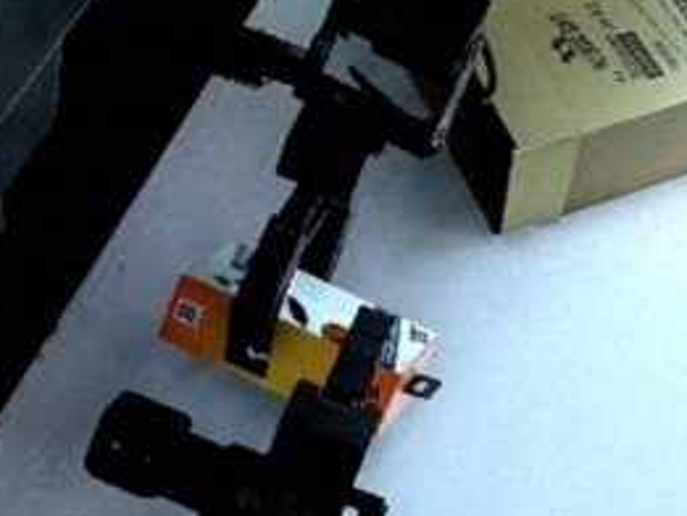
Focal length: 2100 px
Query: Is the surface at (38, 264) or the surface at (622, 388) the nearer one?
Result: The surface at (622, 388)
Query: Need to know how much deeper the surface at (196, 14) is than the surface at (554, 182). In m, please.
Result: Approx. 0.73 meters
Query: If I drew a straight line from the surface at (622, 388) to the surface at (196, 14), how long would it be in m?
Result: Approx. 0.90 meters
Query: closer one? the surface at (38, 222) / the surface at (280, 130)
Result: The surface at (280, 130)
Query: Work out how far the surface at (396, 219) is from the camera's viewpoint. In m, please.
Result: Approx. 1.58 meters
